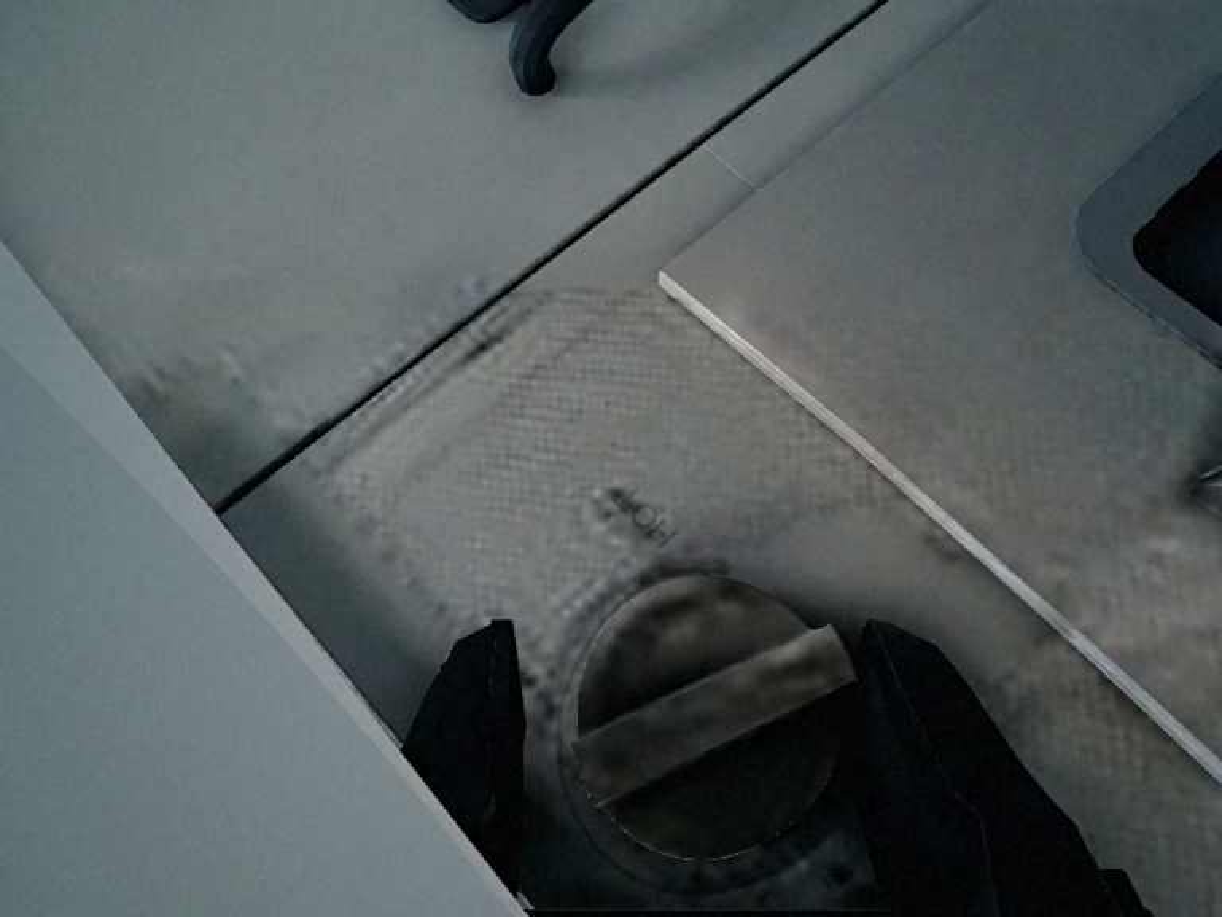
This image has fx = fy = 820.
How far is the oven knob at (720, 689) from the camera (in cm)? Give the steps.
Real size ≈ 4.2 cm
Endpoints: (644, 845), (769, 593)
Size in pixels = √((769 − 644)² + (845 − 593)²) = 281 px
Depth = focal length × real size / size in pixels = 820 × 4.2 / 281 = 12.3 cm
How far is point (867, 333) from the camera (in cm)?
15.7
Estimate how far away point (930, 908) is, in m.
0.098
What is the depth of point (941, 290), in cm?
16.0
